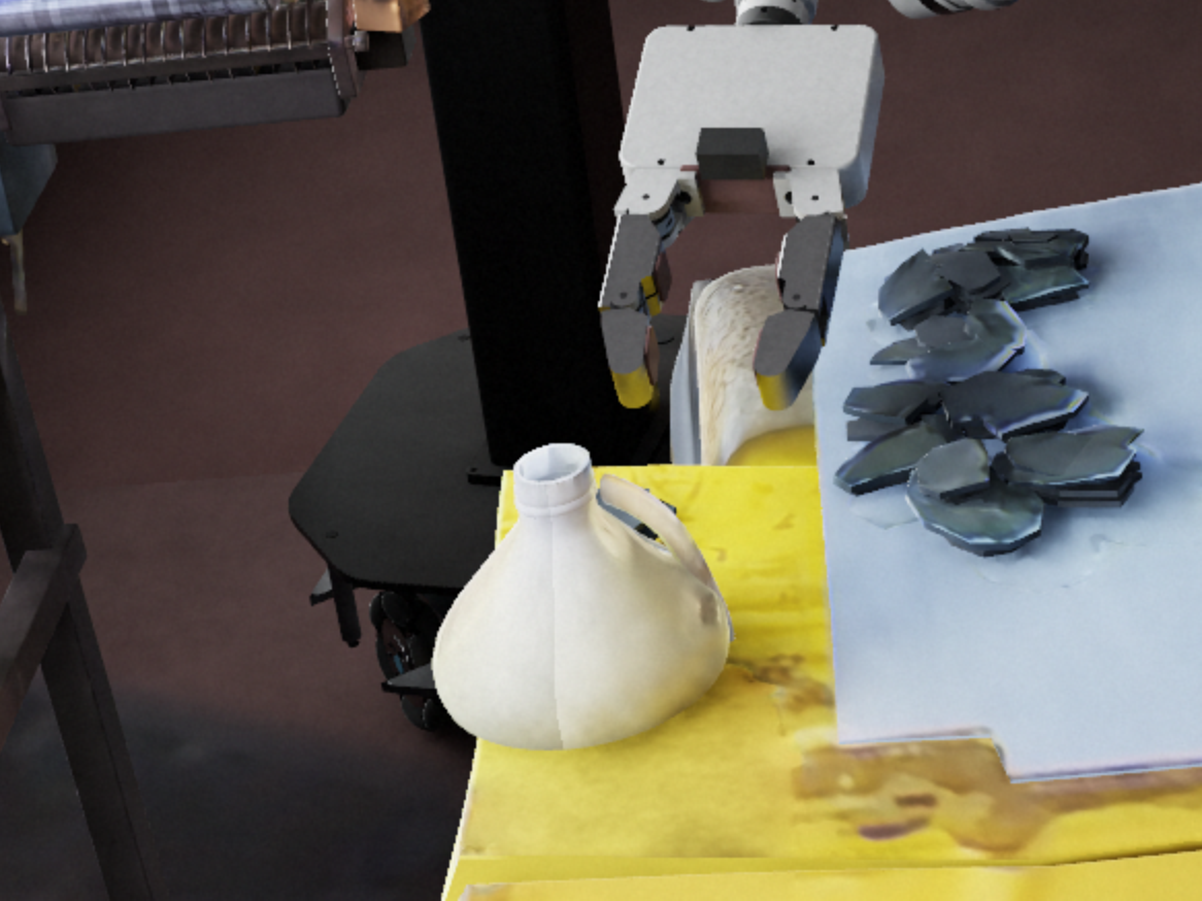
Prompt: From the camera's point of view, which is nearer: the white plastic jug located at 578,590 or the brown wooden block located at 382,5?
Response: white plastic jug

Prompt: Verify: width of the white plastic jug located at 578,590 > 0.22 m?
Response: no

Prompt: How far does the camera sit from the dark flat slab located at 887,403? Use m. A rough figure will do. Digits only.
Response: 1.8

